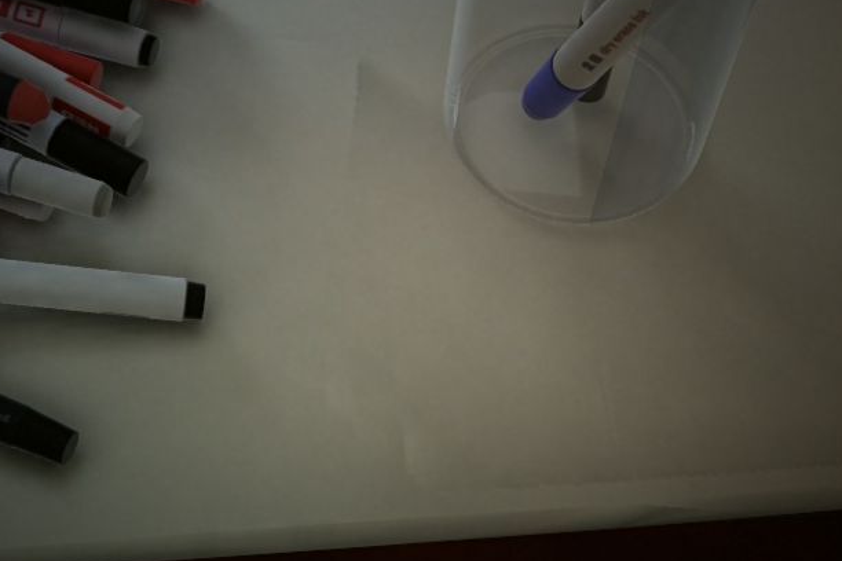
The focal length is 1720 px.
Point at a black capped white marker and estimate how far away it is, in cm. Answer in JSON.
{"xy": [25, 288], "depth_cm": 58.6}
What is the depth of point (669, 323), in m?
0.614
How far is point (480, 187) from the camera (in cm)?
64.0
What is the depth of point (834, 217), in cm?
64.1
